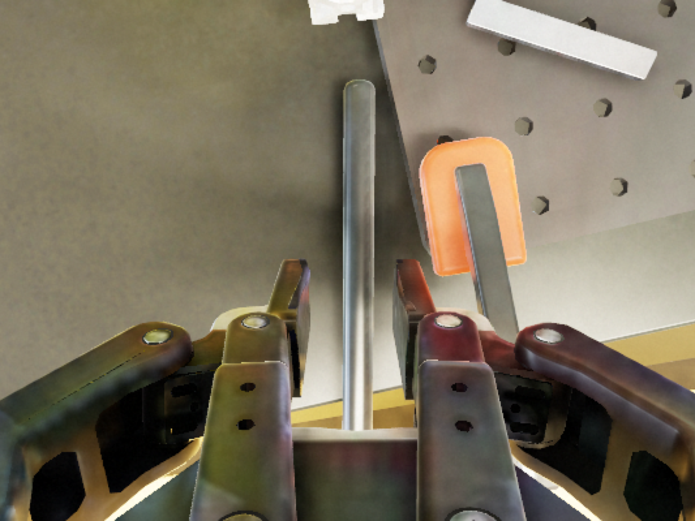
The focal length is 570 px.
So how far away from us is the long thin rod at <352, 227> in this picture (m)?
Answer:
0.182 m
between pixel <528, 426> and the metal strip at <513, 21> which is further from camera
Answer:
the metal strip at <513, 21>
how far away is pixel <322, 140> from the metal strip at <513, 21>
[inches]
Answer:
2.7 in
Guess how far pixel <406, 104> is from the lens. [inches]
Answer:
7.0 in
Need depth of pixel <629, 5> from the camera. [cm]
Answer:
17.7 cm
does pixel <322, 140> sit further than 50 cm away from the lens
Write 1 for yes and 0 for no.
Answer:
0
